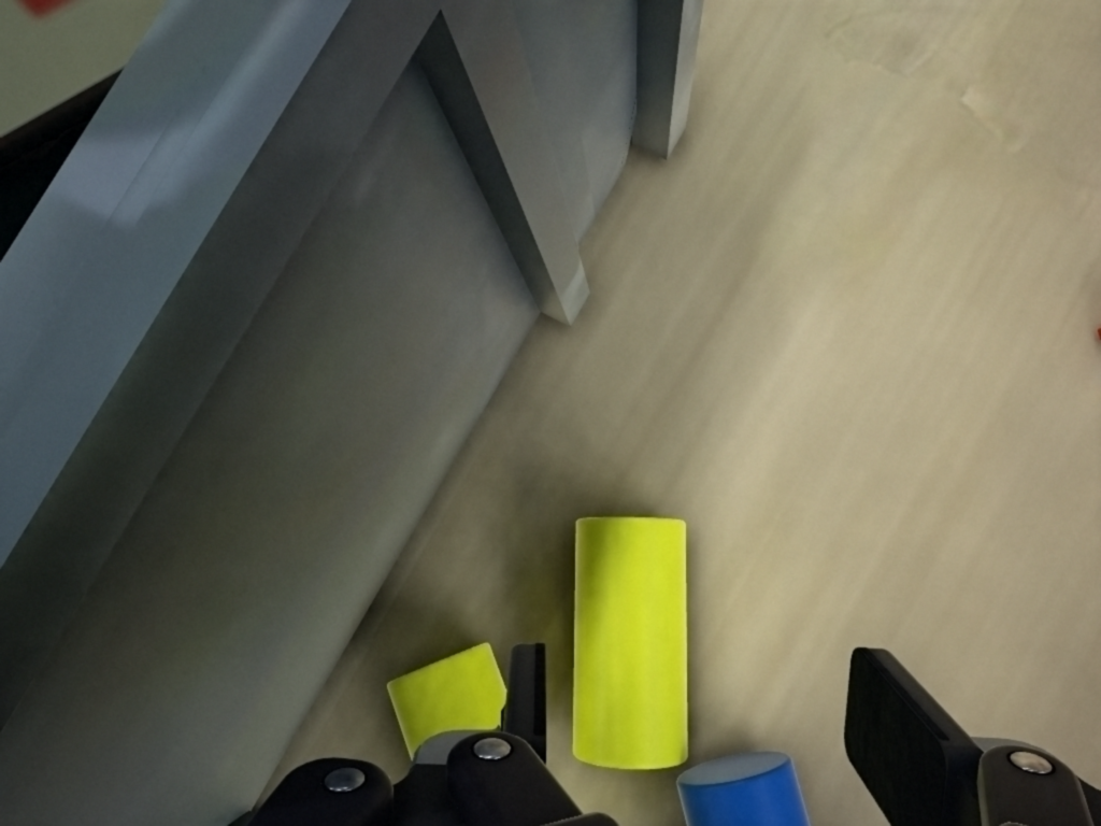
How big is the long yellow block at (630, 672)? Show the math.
Real size ≈ 6.0 cm
Endpoints: (630, 517), (630, 768)
Size in pixels = 768 − 517 = 251 px
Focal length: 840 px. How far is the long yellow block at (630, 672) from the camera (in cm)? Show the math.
Depth = focal length × real size ÷ size in pixels = 840 × 6.0 ÷ 251 = 20.1 cm
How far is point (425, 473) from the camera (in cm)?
23.3
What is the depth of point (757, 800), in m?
0.197
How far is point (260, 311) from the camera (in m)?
0.118
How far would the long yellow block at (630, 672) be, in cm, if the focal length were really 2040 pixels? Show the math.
Depth = focal length × real size ÷ size in pixels = 2040 × 6.0 ÷ 251 = 48.8 cm
